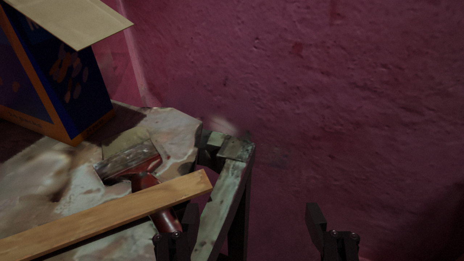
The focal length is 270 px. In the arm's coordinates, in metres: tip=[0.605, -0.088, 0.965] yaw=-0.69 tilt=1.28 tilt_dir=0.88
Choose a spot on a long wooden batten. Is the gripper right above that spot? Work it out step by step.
Long wooden batten: pixel (38, 244)
Going straight down, the gripper lands: below the picture
Error right in the picture ≈ -0.226 m
Error up in the picture ≈ 0.042 m
Picture right, in the arm's axes = (cos(yaw), sin(yaw)) = (cos(-0.69), sin(-0.69)) = (0.771, -0.637)
Picture up, in the arm's axes = (-sin(yaw), cos(yaw)) = (0.637, 0.771)
Move = error right · picture right + error up · picture up = -0.226 · (0.771, -0.637) + 0.042 · (0.637, 0.771) = (-0.147, 0.176) m
New position = tip + move = (0.605, -0.088) + (-0.147, 0.176) = (0.458, 0.088) m
Length of the move = √((-0.147)² + 0.176²) = 0.229 m
Lined up (within 0.02 m)? 0.229 ≥ 0.02, so no
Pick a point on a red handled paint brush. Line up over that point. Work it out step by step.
Red handled paint brush: pixel (120, 151)
Going straight down, the gripper lands: below the picture
Error right in the picture ≈ -0.191 m
Error up in the picture ≈ 0.197 m
Picture right, in the arm's axes = (cos(yaw), sin(yaw)) = (cos(-0.69), sin(-0.69)) = (0.771, -0.637)
Picture up, in the arm's axes = (-sin(yaw), cos(yaw)) = (0.637, 0.771)
Move = error right · picture right + error up · picture up = -0.191 · (0.771, -0.637) + 0.197 · (0.637, 0.771) = (-0.022, 0.274) m
New position = tip + move = (0.605, -0.088) + (-0.022, 0.274) = (0.583, 0.186) m
Length of the move = √((-0.022)² + 0.274²) = 0.275 m
Already lined up (within 0.02 m)? 0.275 ≥ 0.02, so no
